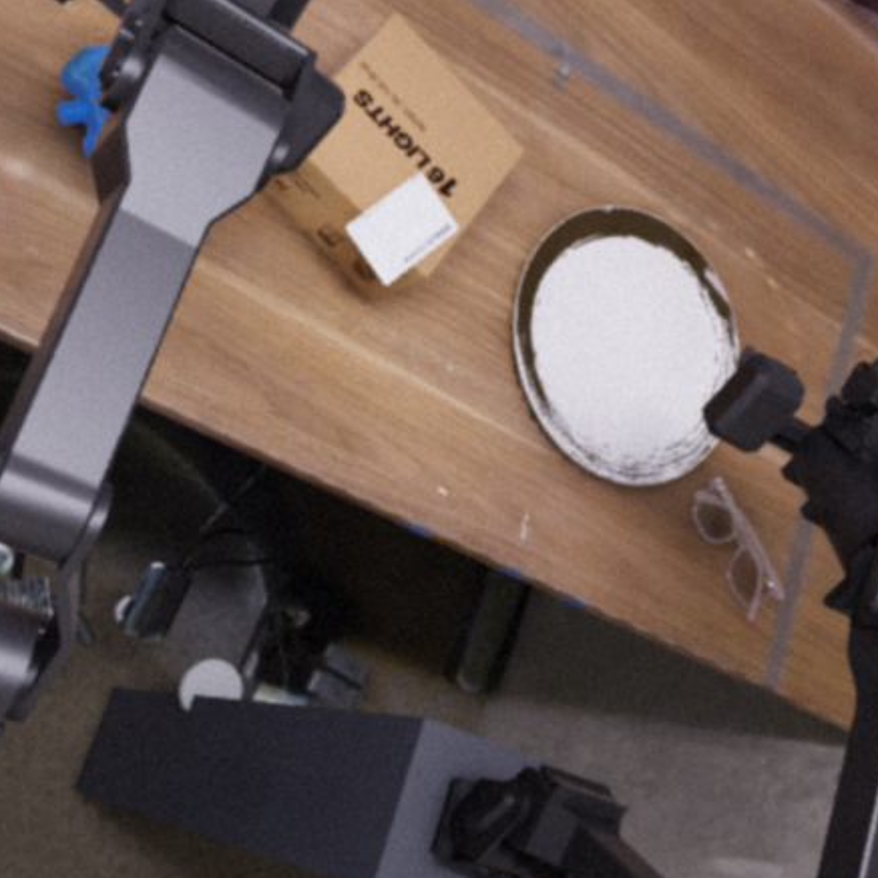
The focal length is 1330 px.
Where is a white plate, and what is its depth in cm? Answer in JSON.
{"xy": [645, 312], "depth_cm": 126.4}
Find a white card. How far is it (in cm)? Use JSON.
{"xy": [402, 213], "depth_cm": 102.6}
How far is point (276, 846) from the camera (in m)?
1.209
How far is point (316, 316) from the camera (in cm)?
107.4
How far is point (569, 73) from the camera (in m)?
1.251
